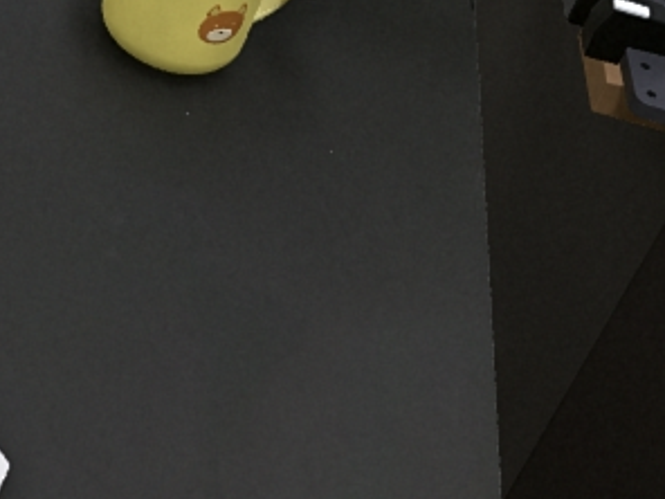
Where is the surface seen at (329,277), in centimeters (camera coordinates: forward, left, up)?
(122.7, 0.2, -1.6)

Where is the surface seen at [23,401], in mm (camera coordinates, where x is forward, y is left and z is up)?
(1083, 149, -73)

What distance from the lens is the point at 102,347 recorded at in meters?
1.128

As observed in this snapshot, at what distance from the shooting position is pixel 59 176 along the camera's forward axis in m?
1.213

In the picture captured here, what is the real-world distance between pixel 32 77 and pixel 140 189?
10.0 cm

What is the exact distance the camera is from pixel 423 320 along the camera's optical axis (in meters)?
1.228

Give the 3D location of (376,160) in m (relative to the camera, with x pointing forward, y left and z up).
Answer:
(1.321, -0.026, 0.053)

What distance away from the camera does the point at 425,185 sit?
4.331ft

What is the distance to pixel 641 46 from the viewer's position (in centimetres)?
143.3

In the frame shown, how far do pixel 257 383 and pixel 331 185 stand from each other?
182mm

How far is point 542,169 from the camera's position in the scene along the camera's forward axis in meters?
1.774

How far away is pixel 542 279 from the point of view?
1710 mm

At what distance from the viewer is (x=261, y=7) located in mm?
1358

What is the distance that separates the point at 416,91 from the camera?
138.9 centimetres

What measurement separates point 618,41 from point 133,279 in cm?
41.8
